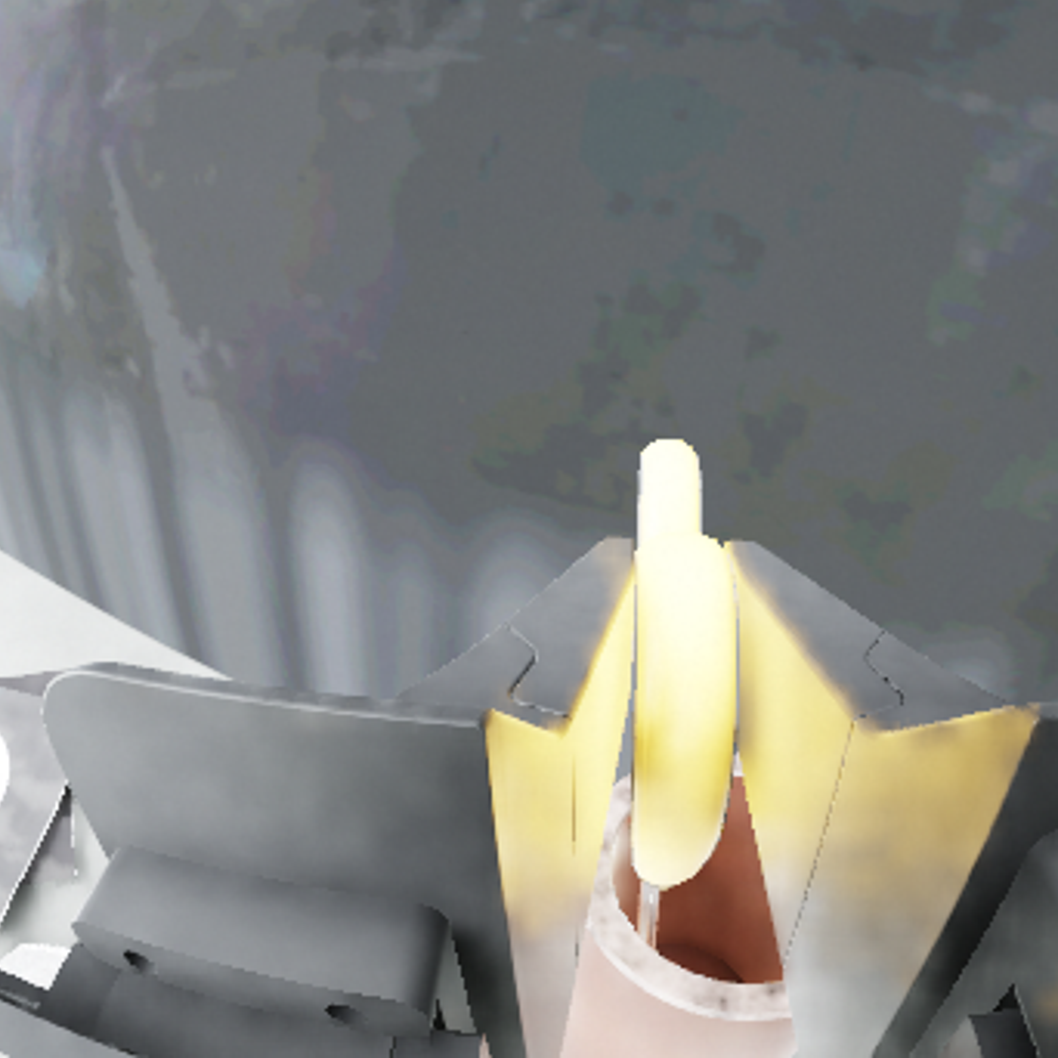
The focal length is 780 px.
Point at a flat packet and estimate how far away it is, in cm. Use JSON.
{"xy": [54, 852], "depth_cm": 22.7}
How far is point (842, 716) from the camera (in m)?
0.060
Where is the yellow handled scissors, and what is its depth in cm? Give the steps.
Location: (663, 719)
Opposite edges: (634, 693), (739, 695)
Span in pixels = sqrt((739 - 634)**2 + (695 - 693)**2) = 105 px
True span ~ 1.2 cm
Distance = focal length * true span / span in pixels = 780 * 1.2 / 105 = 8.9 cm
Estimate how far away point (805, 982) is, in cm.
6.4
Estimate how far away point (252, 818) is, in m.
0.038
